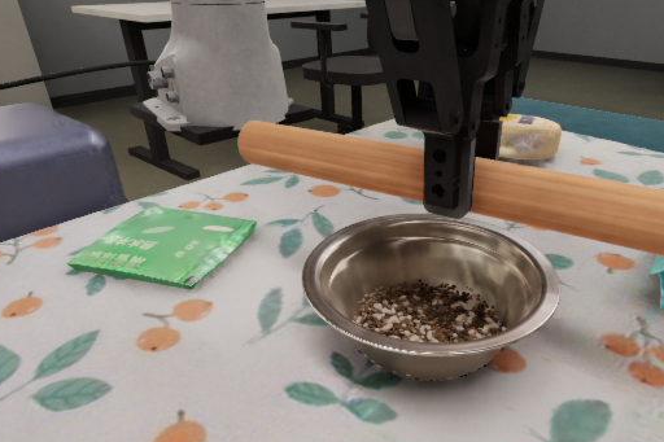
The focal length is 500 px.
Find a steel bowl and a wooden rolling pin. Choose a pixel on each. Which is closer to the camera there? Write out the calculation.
Steel bowl: at (324, 283), depth ≈ 26.3 cm
Wooden rolling pin: at (625, 224), depth ≈ 19.8 cm
Compare the depths: 19.8 < 26.3
Closer: wooden rolling pin
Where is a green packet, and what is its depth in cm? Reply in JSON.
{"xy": [197, 246], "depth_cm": 35.0}
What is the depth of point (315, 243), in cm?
37.8
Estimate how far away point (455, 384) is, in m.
0.249
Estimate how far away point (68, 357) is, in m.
0.265
